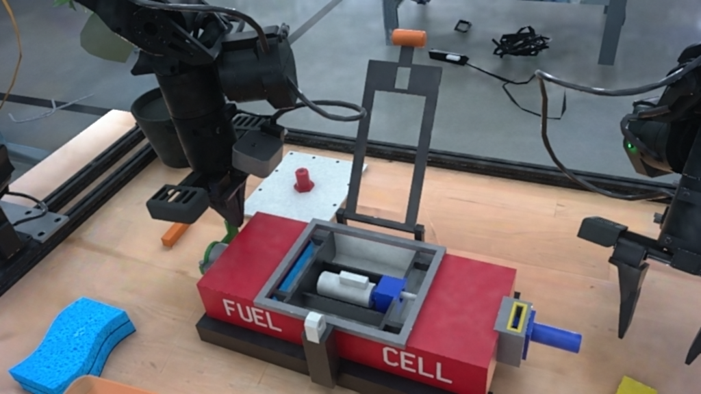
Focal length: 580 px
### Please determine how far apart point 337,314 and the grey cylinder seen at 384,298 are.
2.2 inches.

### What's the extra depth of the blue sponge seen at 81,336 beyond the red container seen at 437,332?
3.4 inches.

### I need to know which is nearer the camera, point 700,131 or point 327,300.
Point 700,131.

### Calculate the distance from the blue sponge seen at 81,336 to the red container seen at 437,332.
14.7 inches.

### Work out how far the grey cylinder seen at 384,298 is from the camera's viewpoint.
22.5 inches.

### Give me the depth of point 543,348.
23.3 inches.

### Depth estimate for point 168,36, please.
20.0 inches.

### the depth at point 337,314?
23.5 inches.

